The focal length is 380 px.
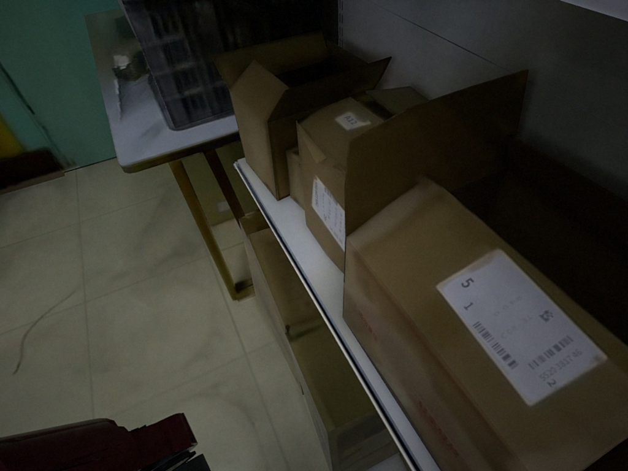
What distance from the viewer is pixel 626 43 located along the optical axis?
34.9 centimetres

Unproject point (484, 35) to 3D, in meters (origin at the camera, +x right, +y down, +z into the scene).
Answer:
(0.220, -0.258, 0.484)

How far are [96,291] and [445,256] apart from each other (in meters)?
1.522

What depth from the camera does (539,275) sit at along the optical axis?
1.159ft

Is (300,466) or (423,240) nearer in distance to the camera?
(423,240)

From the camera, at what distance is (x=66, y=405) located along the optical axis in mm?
1213

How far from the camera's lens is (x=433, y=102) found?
401 millimetres

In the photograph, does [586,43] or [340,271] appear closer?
[586,43]

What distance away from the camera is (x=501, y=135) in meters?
0.468

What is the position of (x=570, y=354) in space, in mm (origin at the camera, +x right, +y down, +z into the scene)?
(215, 100, 315)

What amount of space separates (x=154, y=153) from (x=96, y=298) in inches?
36.94

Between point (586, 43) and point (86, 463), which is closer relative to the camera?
point (86, 463)

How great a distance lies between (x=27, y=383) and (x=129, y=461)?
1.372m

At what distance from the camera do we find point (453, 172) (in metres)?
0.471

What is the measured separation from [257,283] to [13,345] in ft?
3.310

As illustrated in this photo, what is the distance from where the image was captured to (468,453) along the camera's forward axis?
36.2 centimetres

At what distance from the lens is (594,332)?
12.46 inches
